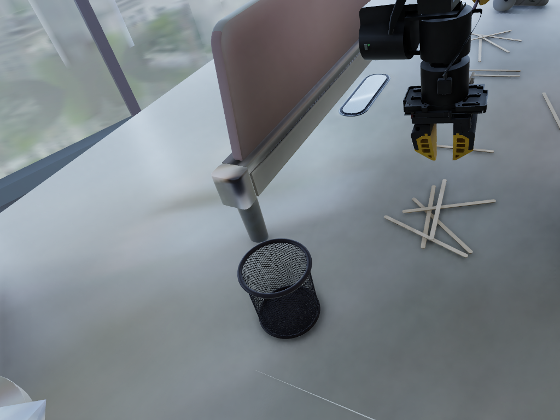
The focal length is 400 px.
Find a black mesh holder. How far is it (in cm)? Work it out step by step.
Location: (299, 326)
Endpoints: (261, 242), (306, 332)
Size in the image = √((306 − 261)² + (332 − 242)²) = 101 px
Real size ≈ 12.8 cm
Depth = focal length × real size ÷ size in the image = 400 × 12.8 ÷ 101 = 50.7 cm
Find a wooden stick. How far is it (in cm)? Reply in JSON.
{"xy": [441, 195], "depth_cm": 64.3}
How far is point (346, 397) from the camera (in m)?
0.448
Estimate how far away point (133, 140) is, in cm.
105.2
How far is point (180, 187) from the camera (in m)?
0.836
